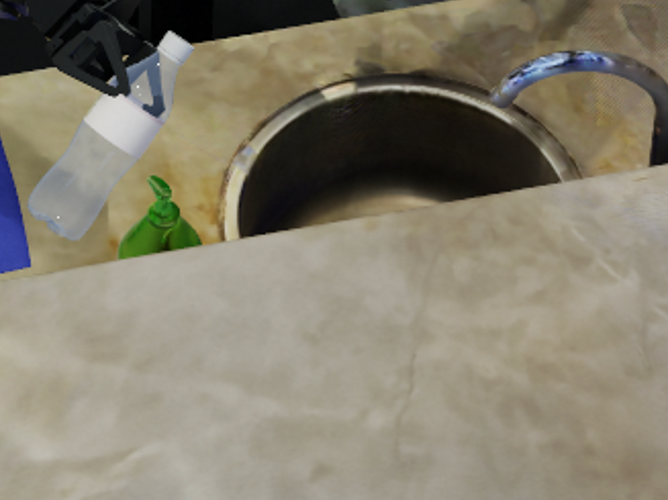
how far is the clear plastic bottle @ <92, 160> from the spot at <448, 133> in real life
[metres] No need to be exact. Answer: 0.6 m
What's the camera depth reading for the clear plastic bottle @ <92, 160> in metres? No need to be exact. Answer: 4.5 m
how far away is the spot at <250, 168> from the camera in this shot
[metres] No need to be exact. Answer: 4.9 m
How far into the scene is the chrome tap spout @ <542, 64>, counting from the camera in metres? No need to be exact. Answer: 4.5 m
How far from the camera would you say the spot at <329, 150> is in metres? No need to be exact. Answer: 5.0 m
